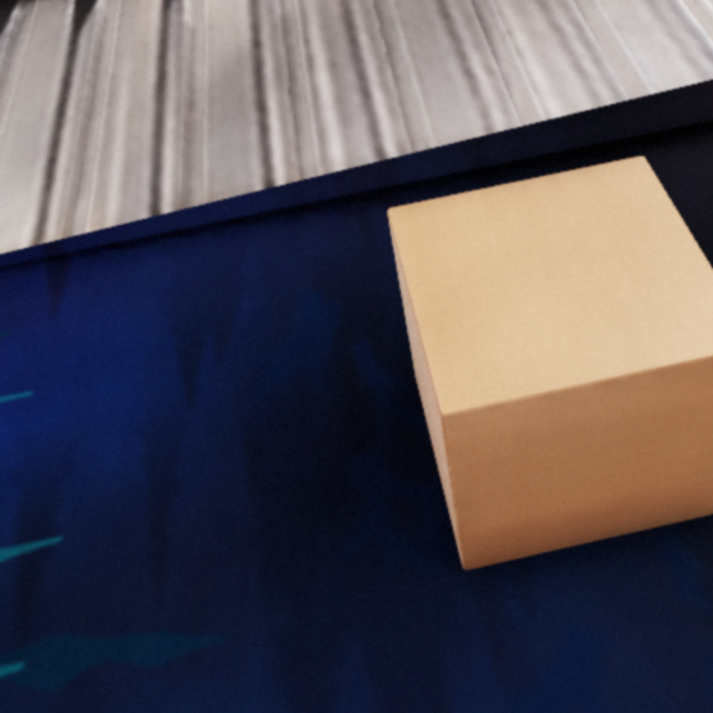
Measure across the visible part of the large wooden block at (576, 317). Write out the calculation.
Real size ≈ 8.2 cm
Endpoints: (544, 176), (626, 533)
Apparent size = sqrt((626 - 544)^2 + (533 - 176)^2) = 366 px
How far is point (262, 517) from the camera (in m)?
0.220
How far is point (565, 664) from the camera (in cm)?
18.9
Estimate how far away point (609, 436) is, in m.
0.177
